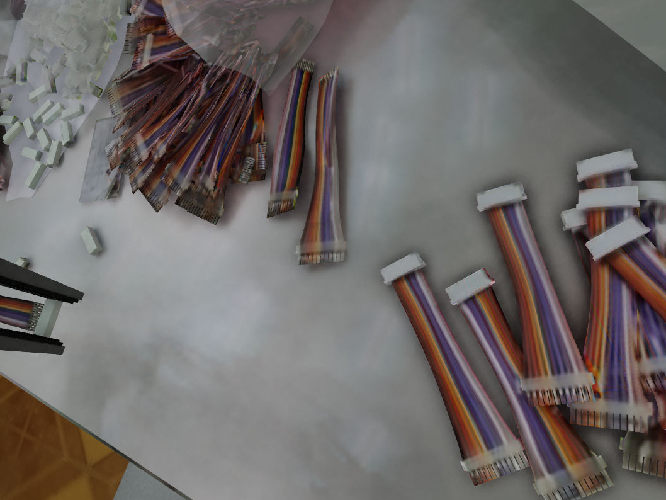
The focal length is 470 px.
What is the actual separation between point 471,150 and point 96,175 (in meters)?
0.272

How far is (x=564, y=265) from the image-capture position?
8.20 inches

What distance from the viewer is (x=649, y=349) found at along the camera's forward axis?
0.578 ft

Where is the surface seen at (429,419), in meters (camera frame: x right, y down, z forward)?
(0.045, 0.078, 0.214)

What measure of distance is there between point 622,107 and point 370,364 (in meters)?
0.169

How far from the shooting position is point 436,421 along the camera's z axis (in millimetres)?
212

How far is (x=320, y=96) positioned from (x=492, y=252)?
14.0cm

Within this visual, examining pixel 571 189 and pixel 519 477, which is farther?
pixel 571 189

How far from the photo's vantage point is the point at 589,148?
21.7 cm

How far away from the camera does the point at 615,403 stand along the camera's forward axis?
17.6 centimetres

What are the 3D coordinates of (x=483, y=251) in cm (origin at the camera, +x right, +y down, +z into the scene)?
(7.3, 0.1, 22.4)

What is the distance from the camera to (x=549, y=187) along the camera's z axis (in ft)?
0.720

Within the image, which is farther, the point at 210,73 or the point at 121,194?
the point at 121,194

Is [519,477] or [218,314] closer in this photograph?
[519,477]

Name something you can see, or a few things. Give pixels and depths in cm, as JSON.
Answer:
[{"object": "capped wire strip", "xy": [541, 439], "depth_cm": 19.1}, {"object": "multicoloured wire strip", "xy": [288, 169], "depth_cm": 27.4}]

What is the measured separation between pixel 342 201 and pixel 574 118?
12.2 cm

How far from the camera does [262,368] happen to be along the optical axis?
0.255 m

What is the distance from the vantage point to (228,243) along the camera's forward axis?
11.31 inches
